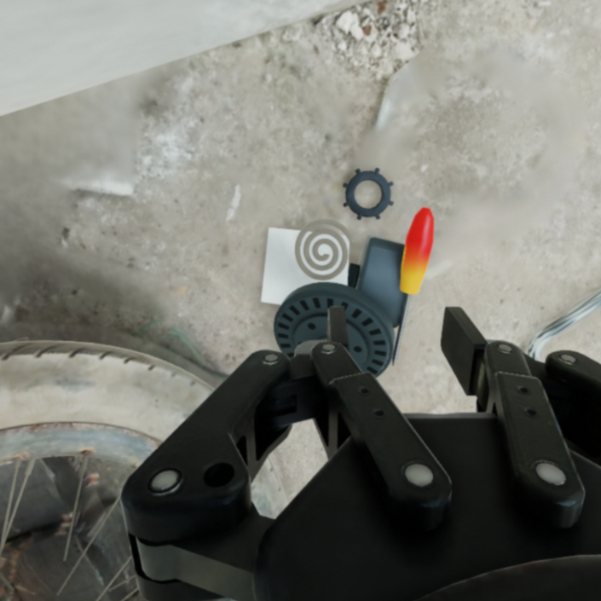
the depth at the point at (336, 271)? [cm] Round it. About 35 cm.
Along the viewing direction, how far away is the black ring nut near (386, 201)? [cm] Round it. About 36 cm.
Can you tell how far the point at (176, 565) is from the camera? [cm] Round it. About 8 cm.
